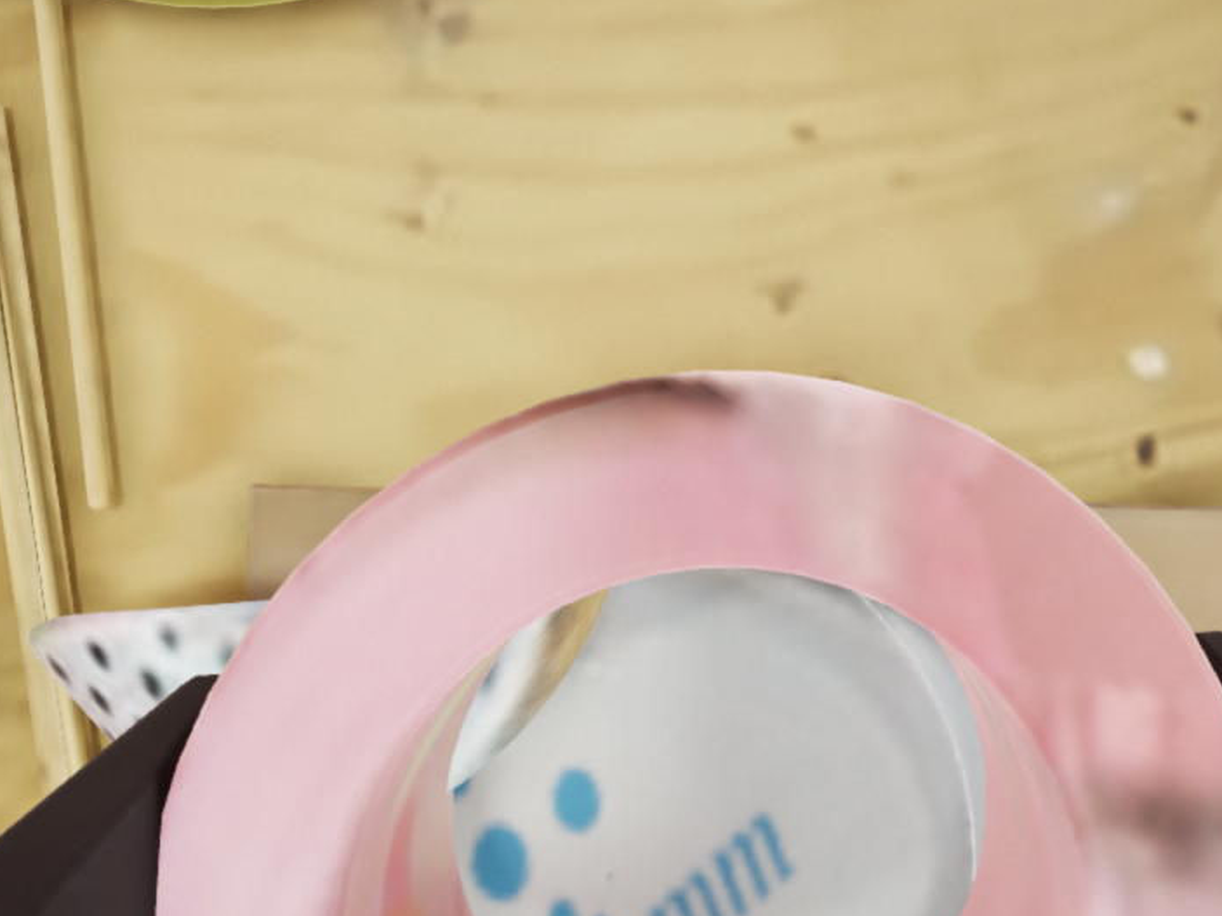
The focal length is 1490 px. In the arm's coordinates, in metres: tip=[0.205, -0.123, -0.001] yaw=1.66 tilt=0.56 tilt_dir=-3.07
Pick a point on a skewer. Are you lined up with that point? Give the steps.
Skewer: at (26, 577)
Where the gripper would land: (705, 635)
Offset right in the picture ≈ -0.077 m
Offset up in the picture ≈ 0.005 m
Picture right, in the arm's axes = (cos(yaw), sin(yaw)) = (cos(1.66), sin(1.66)) = (-0.089, 0.996)
Picture up, in the arm's axes = (-sin(yaw), cos(yaw)) = (-0.996, -0.089)
Move = offset right × picture right + offset up × picture up = -0.077 × (-0.089, 0.996) + 0.005 × (-0.996, -0.089) = (0.002, -0.077) m
Target = tip + move = (0.205, -0.123) + (0.002, -0.077) = (0.207, -0.200) m
Length of the move = √(0.002² + (-0.077)²) = 0.077 m
Lined up (within 0.02 m)? 0.077 ≥ 0.02, so no
